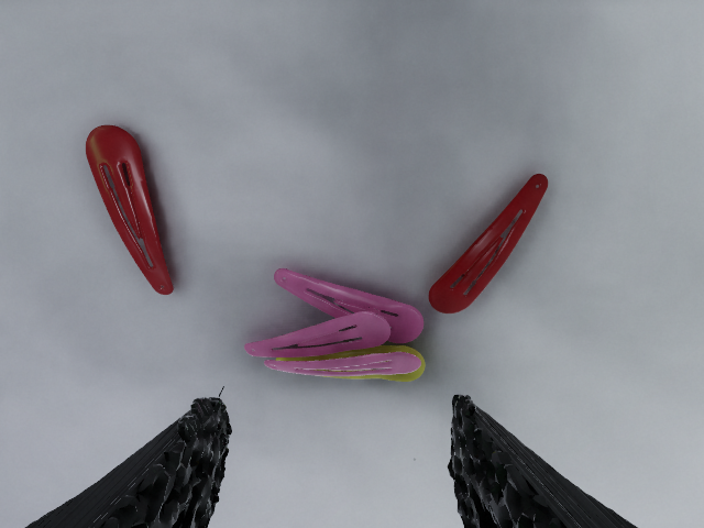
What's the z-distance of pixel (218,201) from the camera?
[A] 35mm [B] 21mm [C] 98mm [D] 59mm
C
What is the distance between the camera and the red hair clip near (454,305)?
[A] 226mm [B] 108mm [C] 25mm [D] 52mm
B
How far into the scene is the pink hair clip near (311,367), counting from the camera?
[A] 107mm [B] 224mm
A
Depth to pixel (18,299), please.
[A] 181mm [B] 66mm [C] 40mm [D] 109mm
D
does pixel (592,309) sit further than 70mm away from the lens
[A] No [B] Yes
B
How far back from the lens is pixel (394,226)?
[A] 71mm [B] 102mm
B
